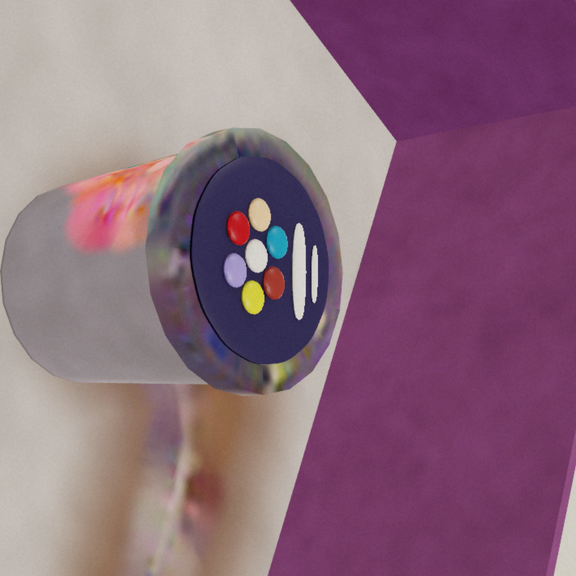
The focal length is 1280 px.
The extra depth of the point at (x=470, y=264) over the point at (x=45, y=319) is 7.4 cm.
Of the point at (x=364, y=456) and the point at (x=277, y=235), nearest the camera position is the point at (x=277, y=235).
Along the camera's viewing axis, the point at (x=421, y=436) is 29.1 cm out.
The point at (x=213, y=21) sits 29.8 cm from the camera.
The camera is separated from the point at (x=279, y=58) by 31.6 cm.
